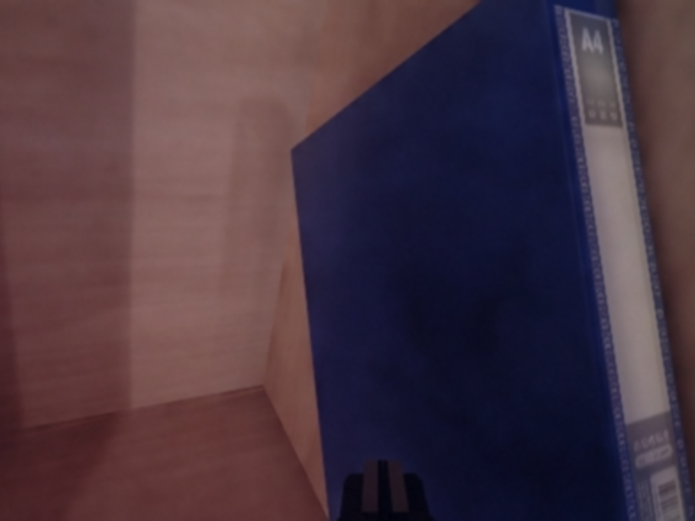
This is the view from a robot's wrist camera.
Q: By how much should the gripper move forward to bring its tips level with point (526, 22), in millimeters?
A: ~21 mm
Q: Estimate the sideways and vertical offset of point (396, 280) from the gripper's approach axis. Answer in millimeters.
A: right: 9 mm, up: 64 mm
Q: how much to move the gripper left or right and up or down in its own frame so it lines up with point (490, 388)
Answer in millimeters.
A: right: 45 mm, up: 28 mm
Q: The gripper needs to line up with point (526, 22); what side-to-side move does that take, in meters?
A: right: 0.052 m
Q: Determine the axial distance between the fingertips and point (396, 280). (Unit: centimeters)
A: ~9.3 cm
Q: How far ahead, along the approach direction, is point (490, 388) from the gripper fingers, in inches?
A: ~1.2 in
